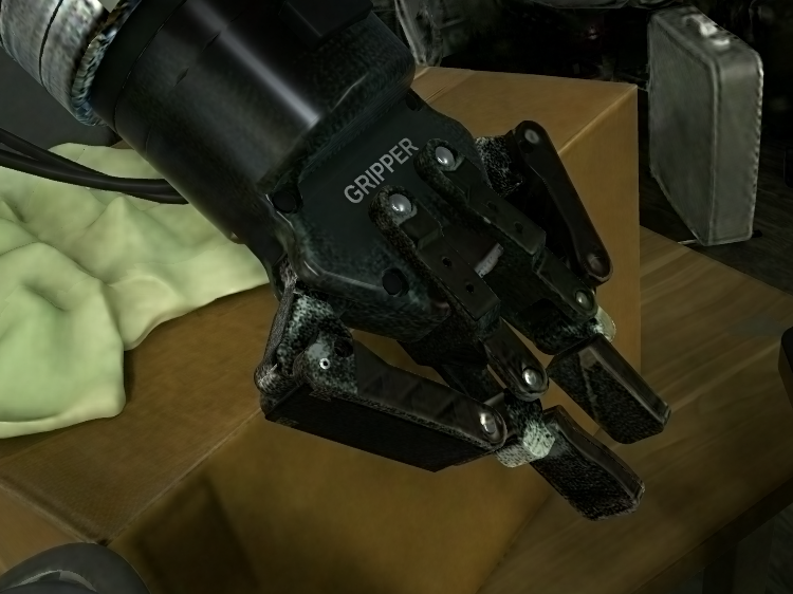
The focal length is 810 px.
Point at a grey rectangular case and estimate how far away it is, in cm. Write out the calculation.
Position in the image: (698, 98)
Edge pixels: (699, 246), (702, 12)
Size in pixels = √((702 − 699)² + (246 − 12)²) = 234 px
Real size ≈ 61.2 cm
Depth = focal length × real size ÷ size in pixels = 810 × 61.2 ÷ 234 = 211.8 cm
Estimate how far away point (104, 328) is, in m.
0.376
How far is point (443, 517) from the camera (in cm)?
49.4
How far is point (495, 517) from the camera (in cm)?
55.2
